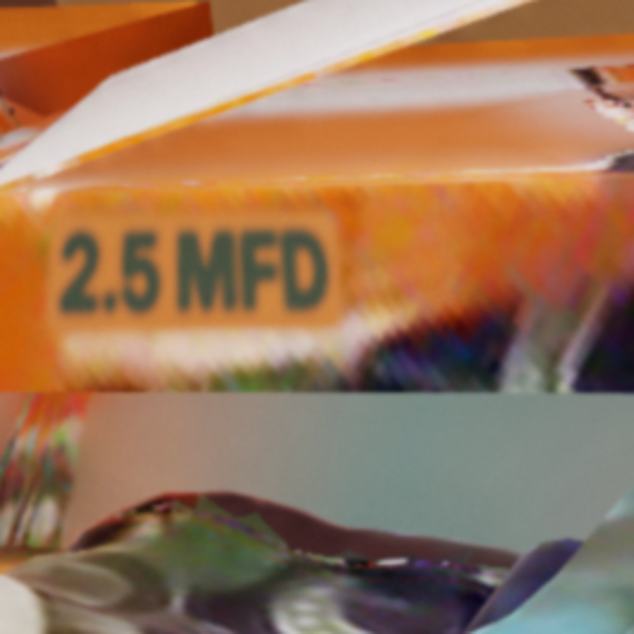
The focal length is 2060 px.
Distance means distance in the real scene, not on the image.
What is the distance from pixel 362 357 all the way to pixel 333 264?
1.1cm

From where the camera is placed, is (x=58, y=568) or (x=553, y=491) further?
(x=553, y=491)

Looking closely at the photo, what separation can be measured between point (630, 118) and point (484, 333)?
4.1cm

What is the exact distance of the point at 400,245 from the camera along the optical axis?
0.765ft

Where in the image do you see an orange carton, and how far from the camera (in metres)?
(113,252), 0.246 metres

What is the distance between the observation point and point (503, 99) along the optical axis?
0.920 ft

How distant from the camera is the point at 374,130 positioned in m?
0.267

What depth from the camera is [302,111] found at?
28.8 centimetres

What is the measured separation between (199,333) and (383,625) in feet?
0.143

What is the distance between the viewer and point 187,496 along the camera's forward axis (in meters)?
0.271

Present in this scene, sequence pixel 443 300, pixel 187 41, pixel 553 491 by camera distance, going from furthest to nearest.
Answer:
1. pixel 187 41
2. pixel 553 491
3. pixel 443 300

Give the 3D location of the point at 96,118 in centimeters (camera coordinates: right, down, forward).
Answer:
(-2.8, -2.5, 26.6)

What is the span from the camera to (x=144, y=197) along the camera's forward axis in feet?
0.795

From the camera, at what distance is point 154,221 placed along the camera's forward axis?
24.3 centimetres

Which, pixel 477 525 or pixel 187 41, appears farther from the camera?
pixel 187 41

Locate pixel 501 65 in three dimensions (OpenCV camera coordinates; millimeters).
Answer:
(28, -38, 310)

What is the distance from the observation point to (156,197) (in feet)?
0.793
